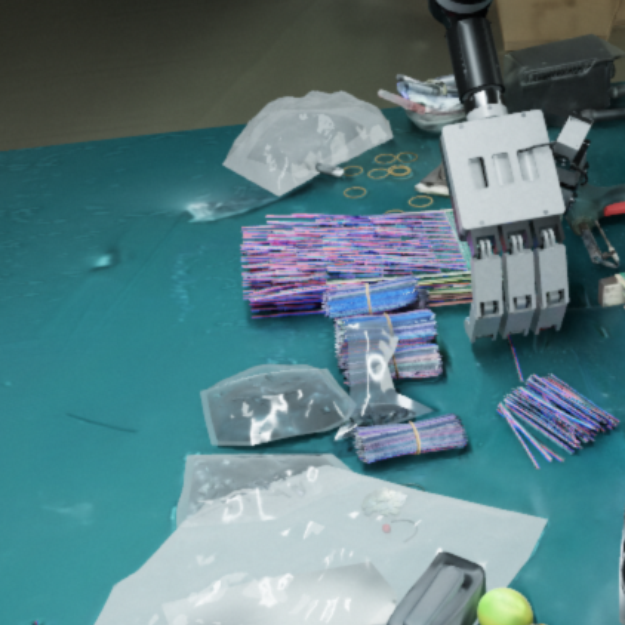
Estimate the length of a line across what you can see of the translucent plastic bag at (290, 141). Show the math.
Actual size ≈ 23.5 cm
Edge pixels: (234, 170), (367, 102)
Apparent size = √((367 − 234)² + (170 − 102)²) = 149 px
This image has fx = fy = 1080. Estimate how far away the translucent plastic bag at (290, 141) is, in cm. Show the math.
Distance = focal length × actual size ÷ apparent size = 1080 × 23.5 ÷ 149 = 170.3 cm
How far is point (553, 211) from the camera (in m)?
1.059
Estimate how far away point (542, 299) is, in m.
1.083
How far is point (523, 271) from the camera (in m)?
1.070
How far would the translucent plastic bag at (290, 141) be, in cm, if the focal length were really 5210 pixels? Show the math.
Distance = focal length × actual size ÷ apparent size = 5210 × 23.5 ÷ 149 = 821.7 cm
